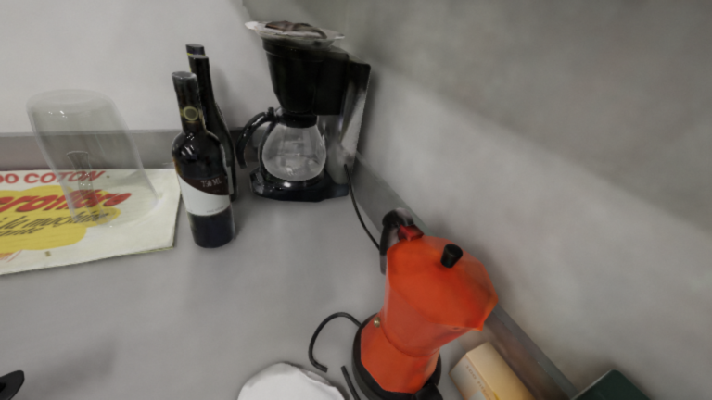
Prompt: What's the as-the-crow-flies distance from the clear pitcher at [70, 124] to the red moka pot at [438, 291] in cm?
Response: About 55.5 cm.

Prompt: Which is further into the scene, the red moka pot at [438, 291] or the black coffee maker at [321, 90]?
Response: The black coffee maker.

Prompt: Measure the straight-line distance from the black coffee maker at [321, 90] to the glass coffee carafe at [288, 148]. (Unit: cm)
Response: About 14.4 cm.

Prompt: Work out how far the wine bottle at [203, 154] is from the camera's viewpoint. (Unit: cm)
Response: About 40.2 cm.

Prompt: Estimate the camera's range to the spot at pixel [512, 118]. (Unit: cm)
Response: About 33.4 cm.

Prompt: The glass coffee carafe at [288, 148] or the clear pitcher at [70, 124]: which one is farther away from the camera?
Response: The glass coffee carafe.

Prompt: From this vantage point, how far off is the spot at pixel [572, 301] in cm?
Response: About 30.4 cm.

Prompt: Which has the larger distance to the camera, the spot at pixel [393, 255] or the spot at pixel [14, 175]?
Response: The spot at pixel [14, 175].

